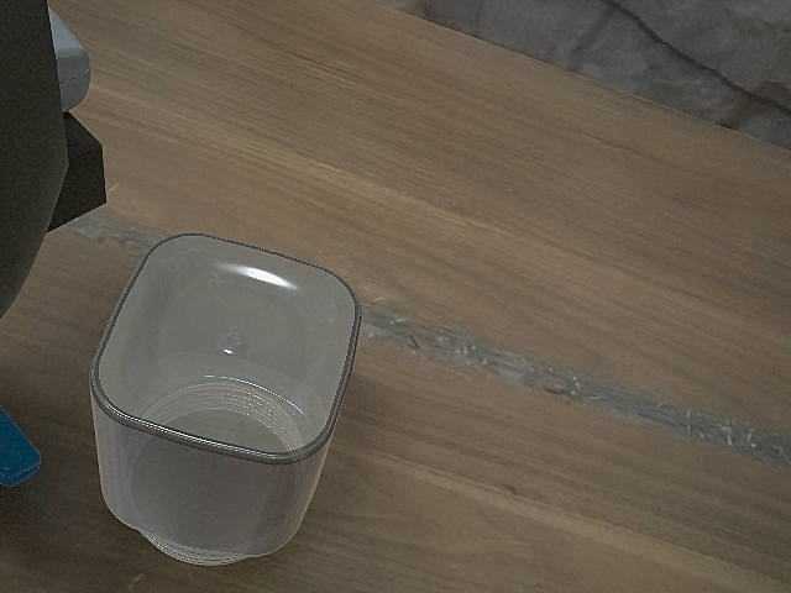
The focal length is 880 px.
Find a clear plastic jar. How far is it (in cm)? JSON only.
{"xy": [210, 450], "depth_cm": 28.4}
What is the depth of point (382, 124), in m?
0.572
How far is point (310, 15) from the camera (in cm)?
61.9
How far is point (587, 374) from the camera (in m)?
0.493
